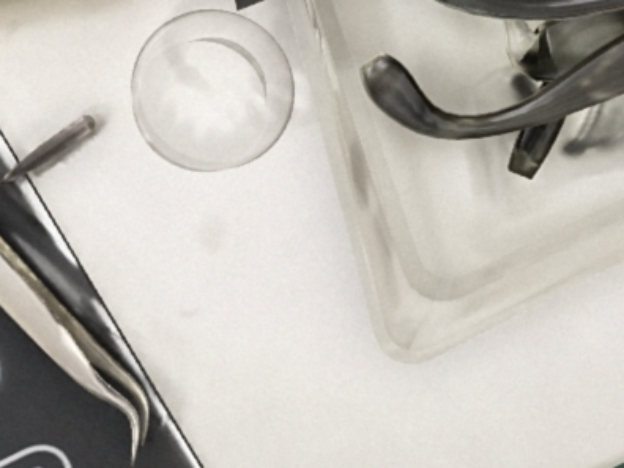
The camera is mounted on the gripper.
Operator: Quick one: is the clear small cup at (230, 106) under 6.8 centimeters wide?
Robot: Yes.
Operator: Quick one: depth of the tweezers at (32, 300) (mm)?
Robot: I'd say 258 millimeters.
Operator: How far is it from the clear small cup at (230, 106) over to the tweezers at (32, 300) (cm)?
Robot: Close to 6.5 centimeters.
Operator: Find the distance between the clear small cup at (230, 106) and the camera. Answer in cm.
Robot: Estimated at 25.6 centimeters.
